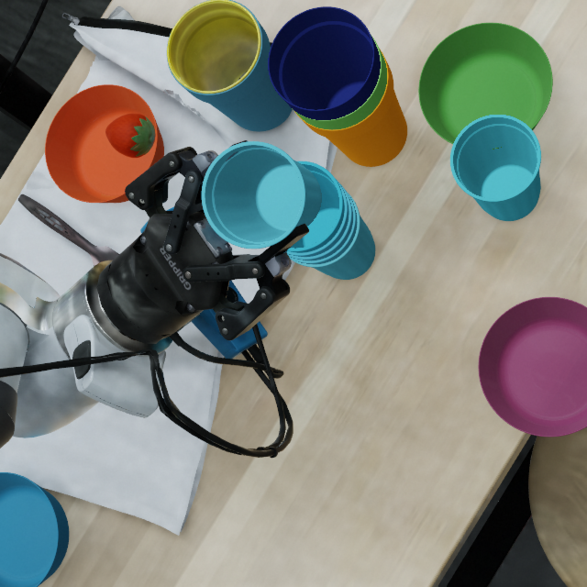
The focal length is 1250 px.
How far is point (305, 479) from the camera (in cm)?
114.9
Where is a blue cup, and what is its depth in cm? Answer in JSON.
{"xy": [257, 98], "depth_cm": 112.4}
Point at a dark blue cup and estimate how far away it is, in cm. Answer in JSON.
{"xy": [344, 71], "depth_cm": 112.3}
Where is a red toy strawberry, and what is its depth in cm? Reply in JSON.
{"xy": [131, 129], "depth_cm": 121.0}
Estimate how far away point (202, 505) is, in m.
1.172
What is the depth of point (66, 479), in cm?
120.2
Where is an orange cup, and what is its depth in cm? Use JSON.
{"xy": [391, 127], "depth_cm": 110.9}
